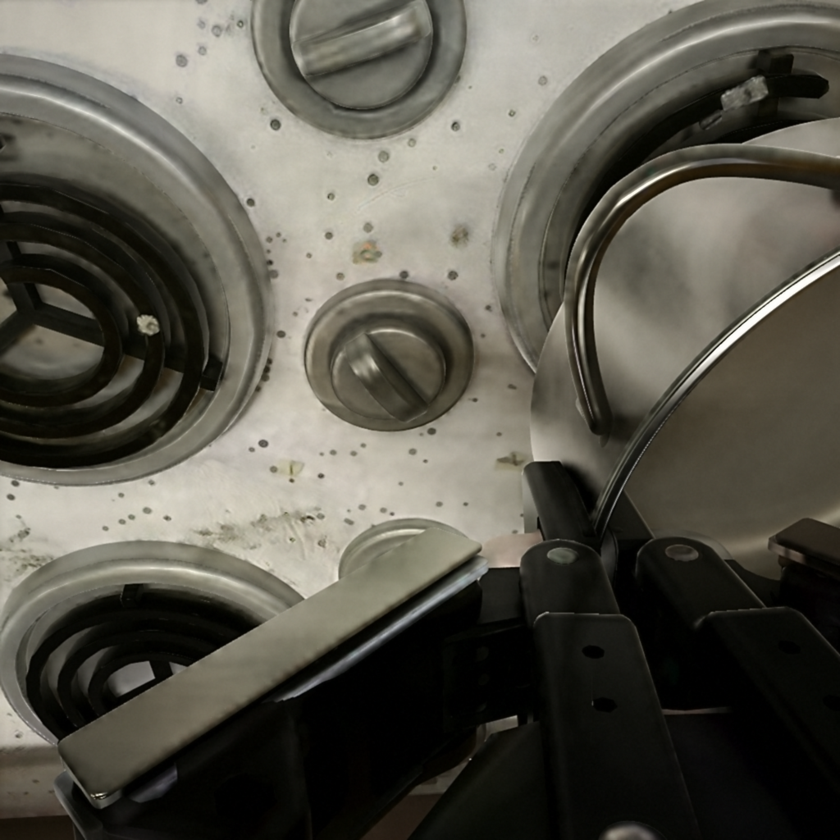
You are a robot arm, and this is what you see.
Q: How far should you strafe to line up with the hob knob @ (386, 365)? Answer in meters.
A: 0.036 meters to the left
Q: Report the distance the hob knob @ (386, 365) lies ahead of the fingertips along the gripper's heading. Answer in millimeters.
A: approx. 94 millimeters
